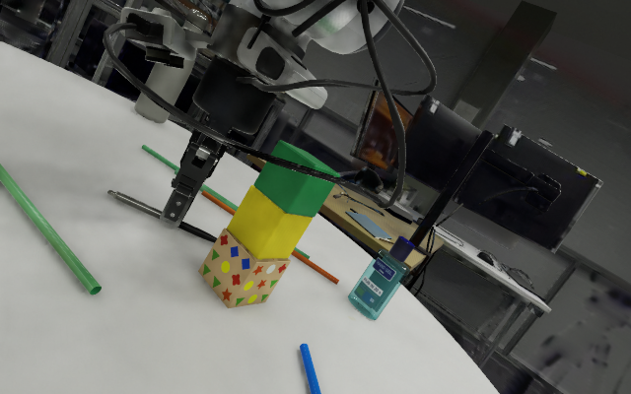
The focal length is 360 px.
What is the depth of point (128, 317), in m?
0.256
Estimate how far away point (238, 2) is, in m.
0.332
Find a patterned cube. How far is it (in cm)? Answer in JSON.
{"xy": [231, 256], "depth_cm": 33.6}
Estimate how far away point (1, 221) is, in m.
0.272
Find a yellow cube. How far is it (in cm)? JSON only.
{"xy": [284, 233], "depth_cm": 33.4}
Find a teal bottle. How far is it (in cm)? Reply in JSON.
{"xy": [365, 297], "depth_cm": 48.1}
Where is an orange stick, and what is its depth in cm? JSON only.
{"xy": [333, 281], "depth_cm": 52.4}
